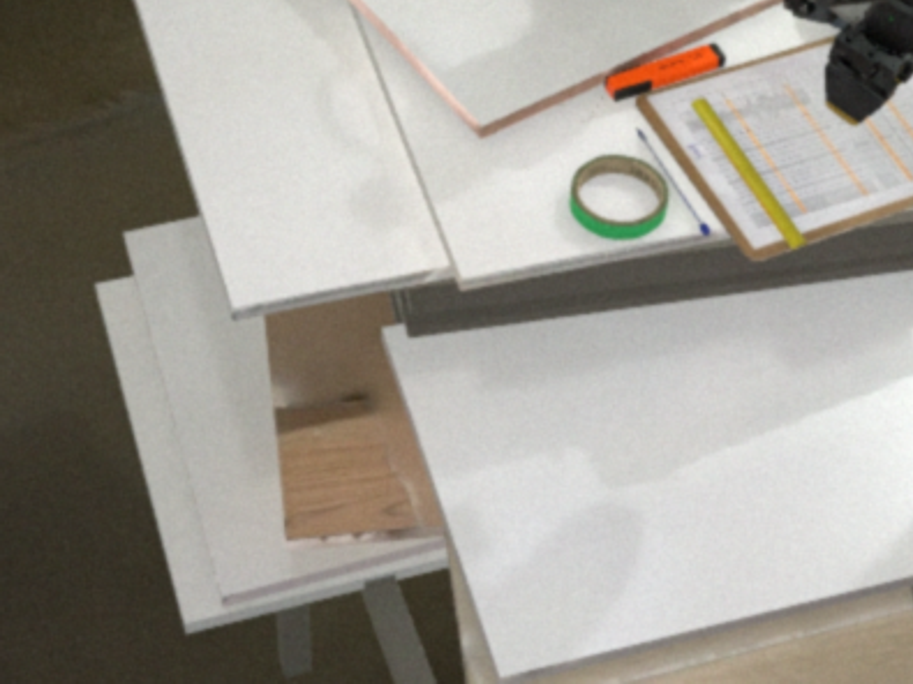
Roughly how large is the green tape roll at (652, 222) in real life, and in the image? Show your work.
True span: about 8.8 cm
Edge pixels: (571, 197), (667, 197)
Apparent span = 667 - 571 = 96 px
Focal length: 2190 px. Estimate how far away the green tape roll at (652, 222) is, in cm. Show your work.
Distance = focal length * true span / apparent span = 2190 * 8.8 / 96 = 200.8 cm
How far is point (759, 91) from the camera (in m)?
2.126
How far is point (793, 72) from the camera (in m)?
2.150
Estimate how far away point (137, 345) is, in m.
2.225
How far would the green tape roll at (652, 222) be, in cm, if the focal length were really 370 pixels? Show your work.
Distance = focal length * true span / apparent span = 370 * 8.8 / 96 = 33.9 cm
